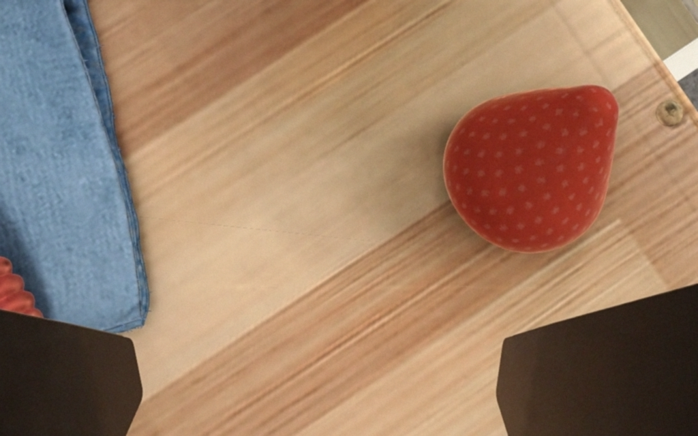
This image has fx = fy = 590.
Operator: Quick one: depth of the red strawberry at (532, 162)?
1. 61 mm
2. 130 mm
Robot: 2
Operator: Quick one: depth of pixel (557, 45)?
1. 102 mm
2. 170 mm
Robot: 2
Operator: Quick one: depth of pixel (187, 58)?
1. 105 mm
2. 169 mm
3. 41 mm
4. 66 mm
Robot: 2
Operator: Quick one: depth of pixel (74, 236)?
1. 317 mm
2. 159 mm
3. 40 mm
4. 79 mm
Robot: 2
Operator: Quick one: depth of pixel (184, 291)?
1. 166 mm
2. 606 mm
3. 255 mm
4. 393 mm
Robot: 1
Operator: Quick one: depth of pixel (178, 269)?
1. 54 mm
2. 291 mm
3. 94 mm
4. 166 mm
Robot: 4
Operator: In three-dimensional space, how far apart are pixel (187, 58) and the red strawberry at (532, 162)?
1. 415 mm
2. 50 mm
3. 205 mm
4. 101 mm
Robot: 4
